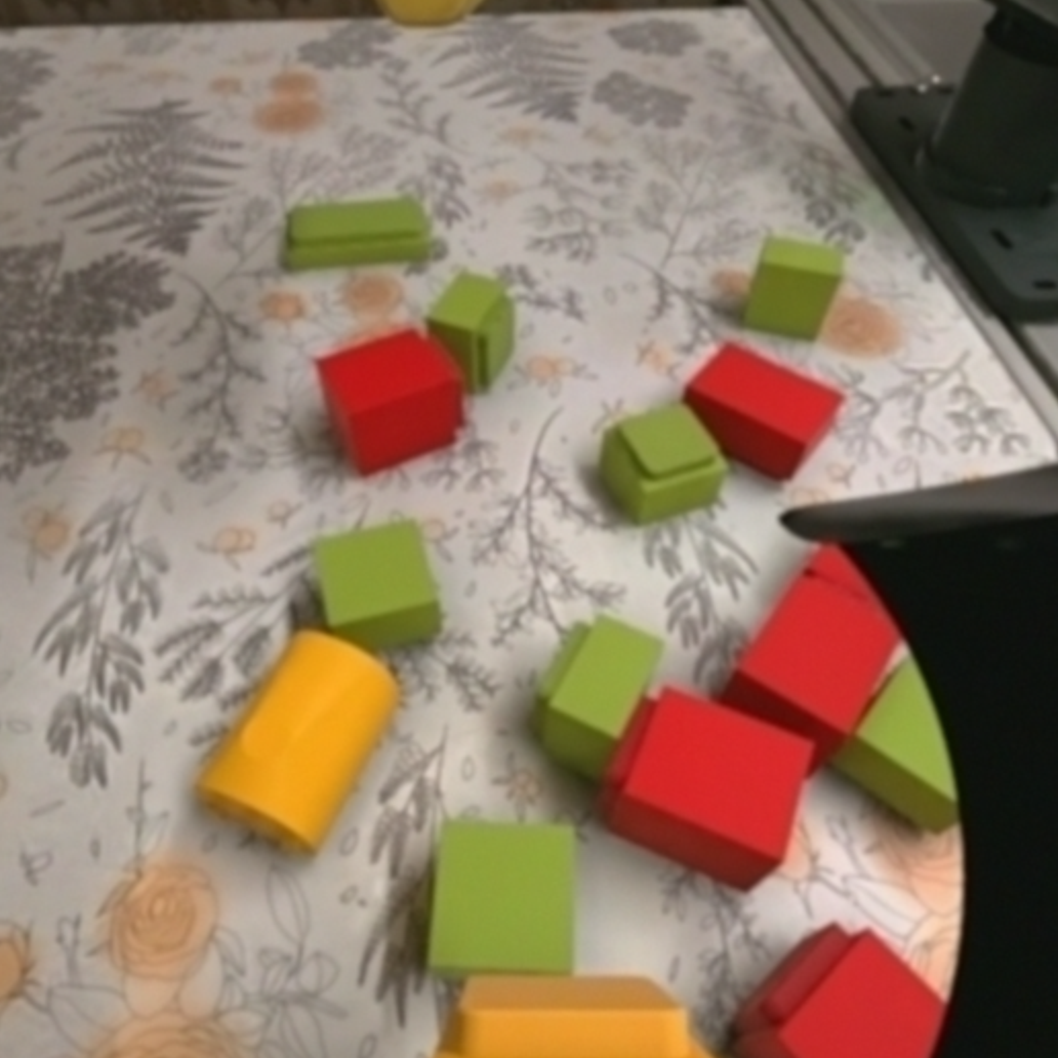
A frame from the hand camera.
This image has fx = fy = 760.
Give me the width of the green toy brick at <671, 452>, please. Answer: around 3.9 centimeters
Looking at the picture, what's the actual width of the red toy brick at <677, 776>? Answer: around 4.3 centimeters
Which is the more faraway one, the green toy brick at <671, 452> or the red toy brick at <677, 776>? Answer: the green toy brick
